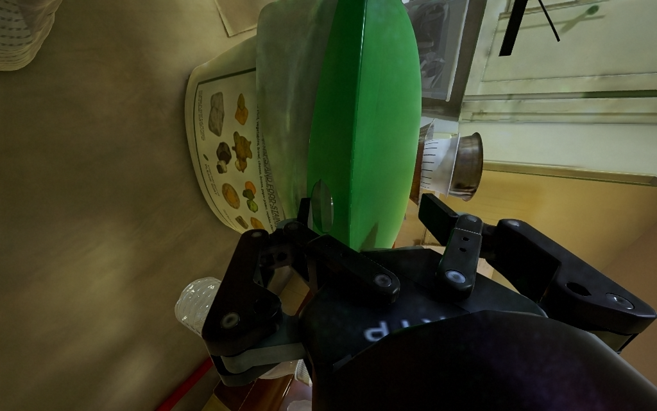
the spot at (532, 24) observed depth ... 922 mm
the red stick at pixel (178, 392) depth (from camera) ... 292 mm
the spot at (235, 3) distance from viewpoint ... 269 mm
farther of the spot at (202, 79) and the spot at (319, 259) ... The spot at (202, 79)
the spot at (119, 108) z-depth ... 193 mm
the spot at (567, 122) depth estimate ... 1057 mm
